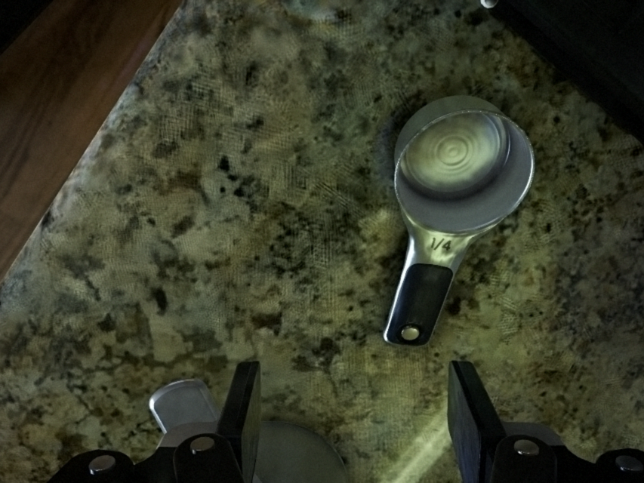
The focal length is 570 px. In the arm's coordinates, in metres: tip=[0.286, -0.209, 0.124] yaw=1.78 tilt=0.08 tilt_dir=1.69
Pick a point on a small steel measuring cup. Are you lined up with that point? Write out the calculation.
Small steel measuring cup: pixel (452, 191)
Spot straight below the gripper: (325, 261)
Gap right in the image ≈ 0.061 m
Gap up in the image ≈ 0.035 m
Image right, in the arm's axes = (cos(yaw), sin(yaw)) = (cos(1.78), sin(1.78)) = (-0.208, 0.978)
Image up, in the arm's axes = (-sin(yaw), cos(yaw)) = (-0.978, -0.208)
Move = gap right * image right + gap up * image up = 0.061 * (-0.208, 0.978) + 0.035 * (-0.978, -0.208) = (-0.047, 0.052) m
New position = tip + move = (0.286, -0.209) + (-0.047, 0.052) = (0.239, -0.157) m
Distance to move = sqrt((-0.047)^2 + 0.052^2) = 0.070 m
Lined up (within 0.02 m)? 0.070 >= 0.02, so no
